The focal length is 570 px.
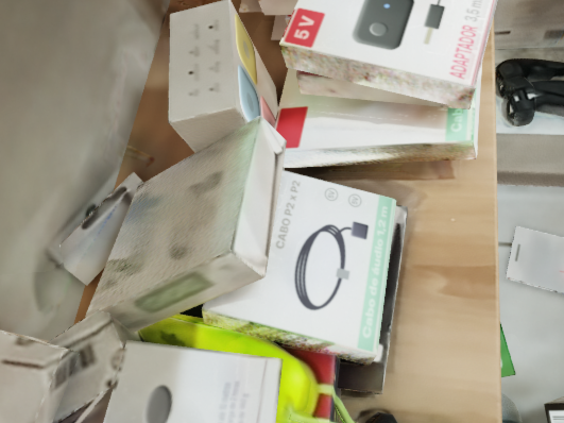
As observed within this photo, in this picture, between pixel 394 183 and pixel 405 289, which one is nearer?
pixel 405 289

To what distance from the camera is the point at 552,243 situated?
0.70 meters

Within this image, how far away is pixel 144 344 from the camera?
0.26m

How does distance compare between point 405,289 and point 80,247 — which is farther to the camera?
point 80,247

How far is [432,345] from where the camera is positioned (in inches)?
11.77

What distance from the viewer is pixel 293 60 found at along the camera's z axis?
280mm

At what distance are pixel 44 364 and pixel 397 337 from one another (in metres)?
0.17

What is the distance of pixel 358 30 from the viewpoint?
26.7 cm

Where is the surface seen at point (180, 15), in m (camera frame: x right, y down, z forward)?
(-0.055, -0.106, 0.303)

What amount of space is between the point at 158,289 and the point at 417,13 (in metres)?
0.18

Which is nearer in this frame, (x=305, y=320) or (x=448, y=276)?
(x=305, y=320)

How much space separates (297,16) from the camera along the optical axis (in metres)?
0.27

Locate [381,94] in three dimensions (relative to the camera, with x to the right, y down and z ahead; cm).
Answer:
(5.3, -6.2, 29.2)

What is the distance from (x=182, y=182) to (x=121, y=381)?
3.76 inches

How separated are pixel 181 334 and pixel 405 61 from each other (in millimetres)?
170

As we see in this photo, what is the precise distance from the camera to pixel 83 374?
0.26 metres

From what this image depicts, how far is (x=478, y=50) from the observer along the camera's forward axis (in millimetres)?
254
